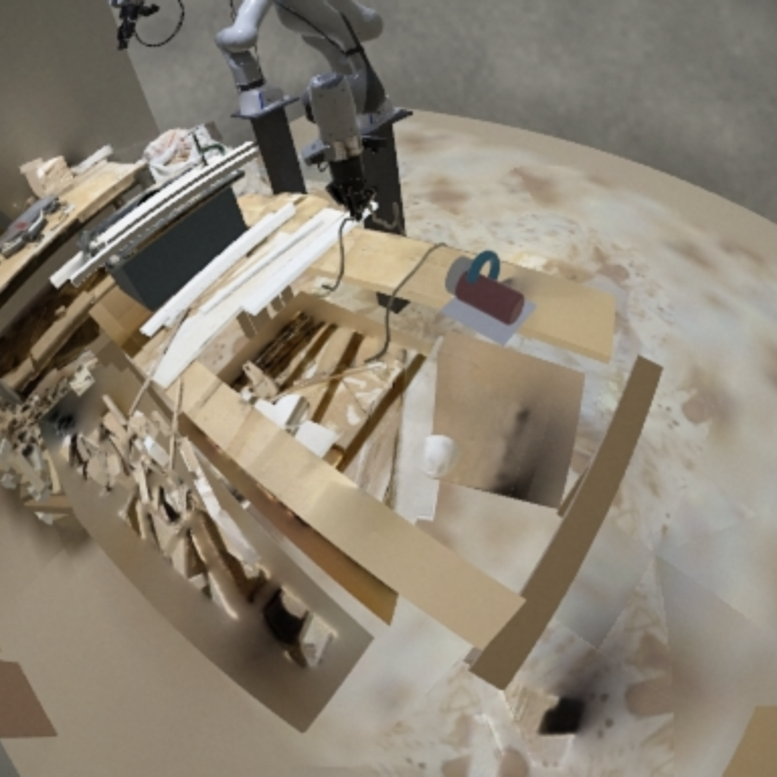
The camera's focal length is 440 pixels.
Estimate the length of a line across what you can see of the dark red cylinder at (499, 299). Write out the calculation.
Actual size ≈ 21.9 cm
Edges: (447, 271), (529, 315)
Size in pixels = √((529 - 447)² + (315 - 271)²) = 93 px
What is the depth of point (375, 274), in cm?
114.6
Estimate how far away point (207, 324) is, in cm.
112.0
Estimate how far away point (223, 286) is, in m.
1.214
